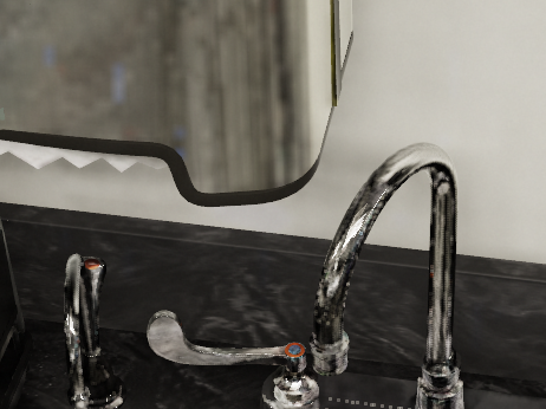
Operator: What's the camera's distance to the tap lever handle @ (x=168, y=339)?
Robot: 1.33 m
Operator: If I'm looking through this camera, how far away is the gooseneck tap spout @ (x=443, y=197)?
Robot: 1.21 m
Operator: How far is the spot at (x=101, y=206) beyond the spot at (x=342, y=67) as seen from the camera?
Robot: 0.25 m
